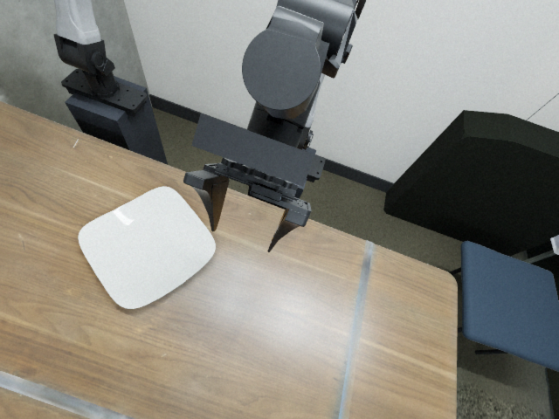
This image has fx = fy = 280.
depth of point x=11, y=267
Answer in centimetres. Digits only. 52.0
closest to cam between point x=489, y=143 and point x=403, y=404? point x=403, y=404
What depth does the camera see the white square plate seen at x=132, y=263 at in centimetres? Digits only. 55.4
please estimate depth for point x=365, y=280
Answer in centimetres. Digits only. 62.6
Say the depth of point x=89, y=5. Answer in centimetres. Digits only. 58.0
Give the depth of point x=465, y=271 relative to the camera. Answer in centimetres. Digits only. 118.7
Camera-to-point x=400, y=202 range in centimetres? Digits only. 166.8
